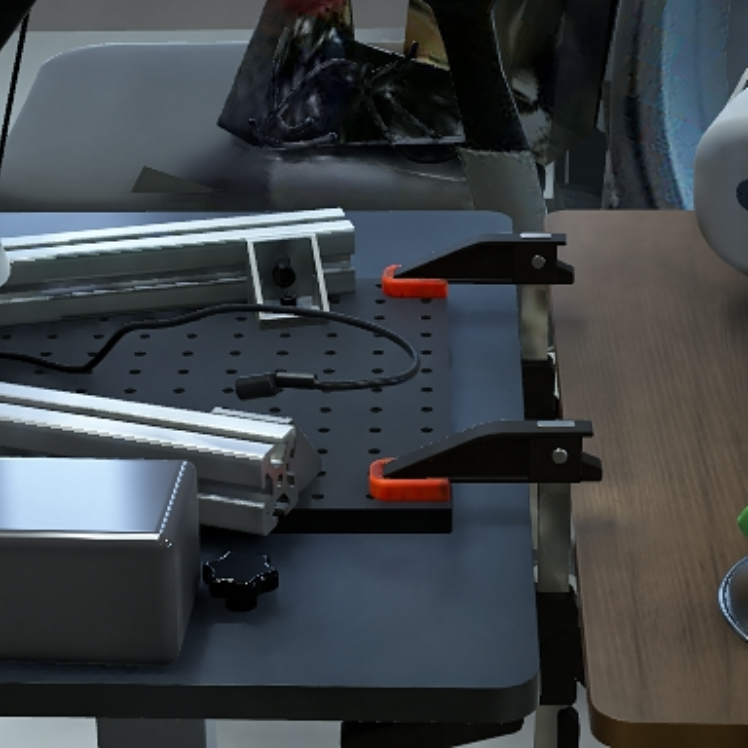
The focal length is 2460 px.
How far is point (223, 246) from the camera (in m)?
1.36
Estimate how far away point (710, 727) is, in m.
0.98
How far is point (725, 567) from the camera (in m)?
1.10
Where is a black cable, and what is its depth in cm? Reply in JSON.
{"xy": [300, 378], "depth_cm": 103.0}
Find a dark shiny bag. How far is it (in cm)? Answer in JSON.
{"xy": [279, 90], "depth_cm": 219.2}
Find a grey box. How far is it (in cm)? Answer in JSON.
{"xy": [32, 569], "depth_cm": 100.8}
